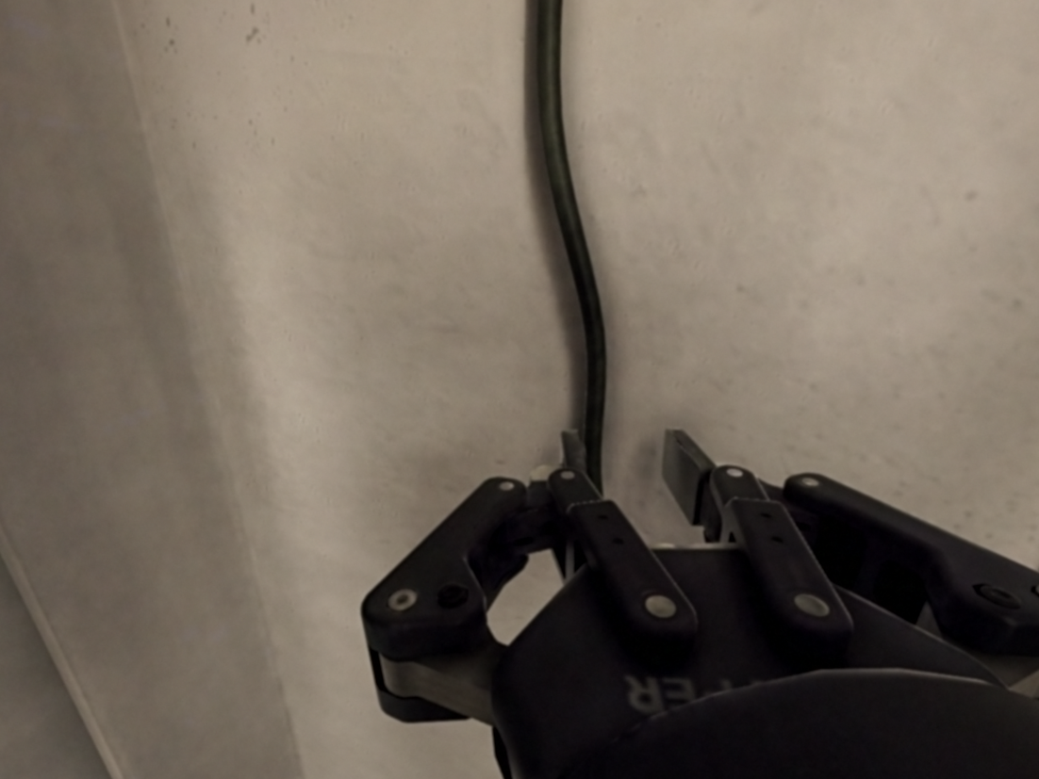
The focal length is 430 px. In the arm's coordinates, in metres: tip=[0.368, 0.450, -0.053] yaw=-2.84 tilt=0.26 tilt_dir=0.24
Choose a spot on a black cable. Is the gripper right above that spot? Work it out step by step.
Black cable: pixel (547, 24)
Spot straight below the gripper: (623, 429)
Gap right in the image ≈ -0.029 m
Gap up in the image ≈ 0.143 m
Image right, in the arm's axes = (cos(yaw), sin(yaw)) = (cos(-2.84), sin(-2.84)) = (-0.955, -0.297)
Image up, in the arm's axes = (-sin(yaw), cos(yaw)) = (0.297, -0.955)
Move = gap right × image right + gap up × image up = -0.029 × (-0.955, -0.297) + 0.143 × (0.297, -0.955) = (0.070, -0.128) m
New position = tip + move = (0.368, 0.450) + (0.070, -0.128) = (0.438, 0.322) m
Distance to move = √(0.070² + (-0.128)²) = 0.146 m
Lined up (within 0.02 m)? 0.146 ≥ 0.02, so no
